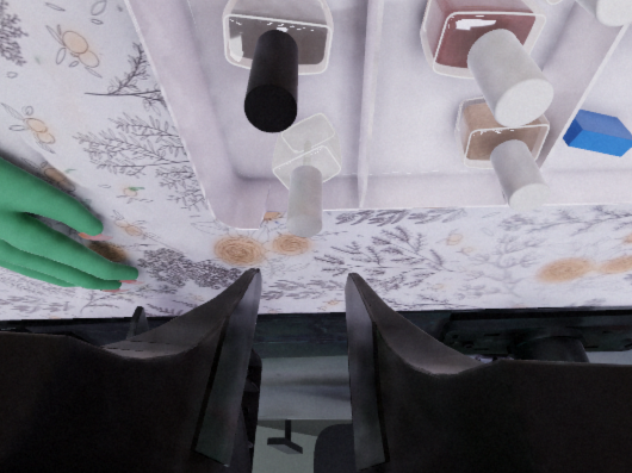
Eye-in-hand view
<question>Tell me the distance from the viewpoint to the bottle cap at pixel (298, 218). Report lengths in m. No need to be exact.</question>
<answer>In camera coordinates, the bottle cap at pixel (298, 218) has a depth of 0.15 m.</answer>
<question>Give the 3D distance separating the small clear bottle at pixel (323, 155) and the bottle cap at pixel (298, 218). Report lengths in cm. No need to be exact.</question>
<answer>The vector from the small clear bottle at pixel (323, 155) to the bottle cap at pixel (298, 218) has a length of 4 cm.</answer>
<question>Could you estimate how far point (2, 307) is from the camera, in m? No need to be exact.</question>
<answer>The depth of point (2, 307) is 0.37 m.</answer>
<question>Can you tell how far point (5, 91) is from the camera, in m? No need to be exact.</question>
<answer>The camera is separated from point (5, 91) by 0.18 m.</answer>
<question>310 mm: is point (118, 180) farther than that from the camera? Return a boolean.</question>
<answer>False</answer>
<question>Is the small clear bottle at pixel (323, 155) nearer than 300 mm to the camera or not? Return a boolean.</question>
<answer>True</answer>
